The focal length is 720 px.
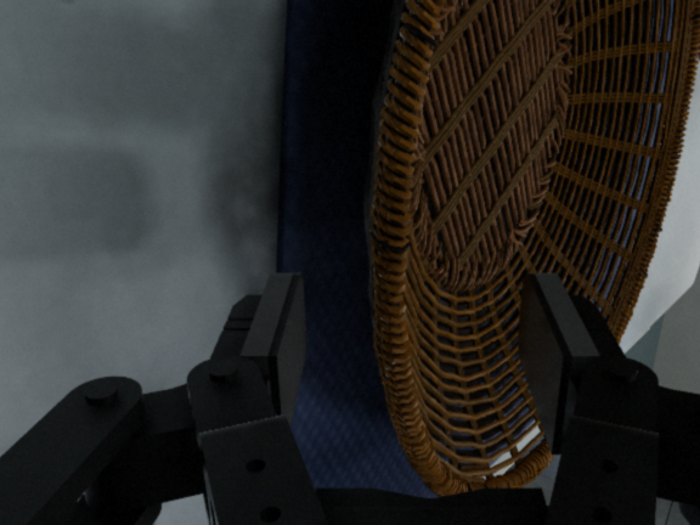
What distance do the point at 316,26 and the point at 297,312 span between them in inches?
3.60

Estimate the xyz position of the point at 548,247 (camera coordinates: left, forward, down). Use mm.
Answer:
(-101, 362, -8)

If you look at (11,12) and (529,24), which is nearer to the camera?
(11,12)

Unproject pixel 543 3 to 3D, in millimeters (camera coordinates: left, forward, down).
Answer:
(-83, 304, -111)

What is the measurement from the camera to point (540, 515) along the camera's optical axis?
9.2cm

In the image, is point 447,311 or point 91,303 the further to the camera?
point 447,311

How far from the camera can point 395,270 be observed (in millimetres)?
170

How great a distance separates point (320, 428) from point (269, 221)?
0.08 metres

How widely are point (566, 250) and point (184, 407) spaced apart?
0.28 m

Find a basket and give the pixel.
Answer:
[502, 118]

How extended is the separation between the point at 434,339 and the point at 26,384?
15.0 centimetres

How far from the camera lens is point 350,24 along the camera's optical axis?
0.703ft

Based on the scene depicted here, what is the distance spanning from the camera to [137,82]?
16.8cm

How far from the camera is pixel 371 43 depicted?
0.22 m

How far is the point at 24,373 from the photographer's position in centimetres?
16.3

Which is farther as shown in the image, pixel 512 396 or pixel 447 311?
pixel 512 396

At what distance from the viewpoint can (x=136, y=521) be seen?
119mm

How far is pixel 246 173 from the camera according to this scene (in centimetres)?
20.3
